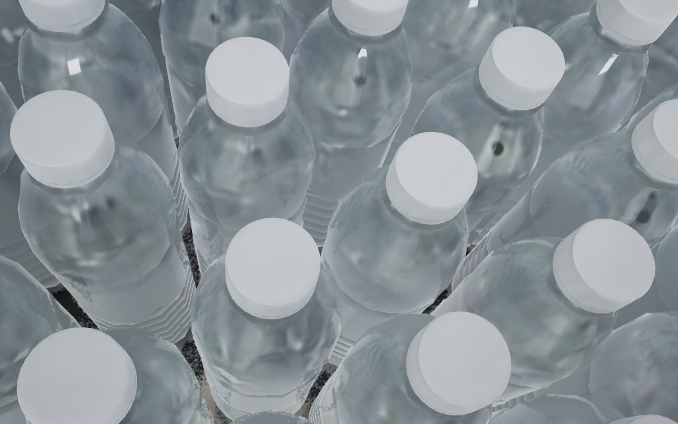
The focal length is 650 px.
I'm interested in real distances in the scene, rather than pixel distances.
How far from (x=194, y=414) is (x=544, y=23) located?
244 mm

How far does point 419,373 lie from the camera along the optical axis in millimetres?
183

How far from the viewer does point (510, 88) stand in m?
0.23

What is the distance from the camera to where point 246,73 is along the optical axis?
216mm

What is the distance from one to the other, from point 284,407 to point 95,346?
0.13m

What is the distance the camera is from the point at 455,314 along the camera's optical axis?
0.19 m

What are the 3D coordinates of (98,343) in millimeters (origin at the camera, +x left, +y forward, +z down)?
(64, 174, 35)

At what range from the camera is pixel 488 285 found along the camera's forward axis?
0.24 metres

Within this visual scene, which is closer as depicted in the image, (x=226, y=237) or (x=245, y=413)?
(x=226, y=237)

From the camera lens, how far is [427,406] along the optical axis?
0.643 ft

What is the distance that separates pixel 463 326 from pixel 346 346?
0.500ft

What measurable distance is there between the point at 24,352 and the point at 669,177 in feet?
0.77

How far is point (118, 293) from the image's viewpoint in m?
0.26

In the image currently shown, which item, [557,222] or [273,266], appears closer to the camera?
[273,266]

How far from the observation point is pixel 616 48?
0.26m

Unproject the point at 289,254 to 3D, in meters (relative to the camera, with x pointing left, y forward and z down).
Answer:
(0.015, 0.191, 0.013)

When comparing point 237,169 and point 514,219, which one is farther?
point 514,219
